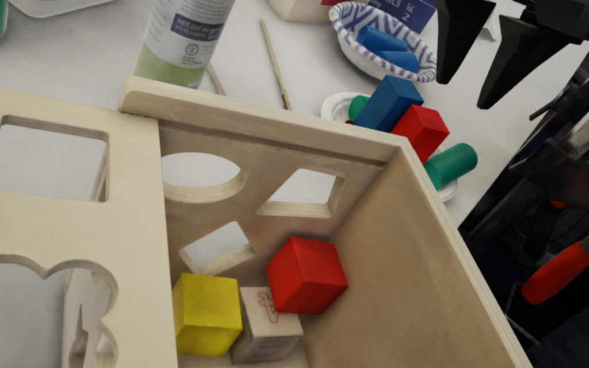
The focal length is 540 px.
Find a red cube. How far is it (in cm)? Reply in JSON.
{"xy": [291, 276], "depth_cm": 27.7}
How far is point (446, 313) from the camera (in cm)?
22.0
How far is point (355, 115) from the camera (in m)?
0.531
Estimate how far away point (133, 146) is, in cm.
19.7
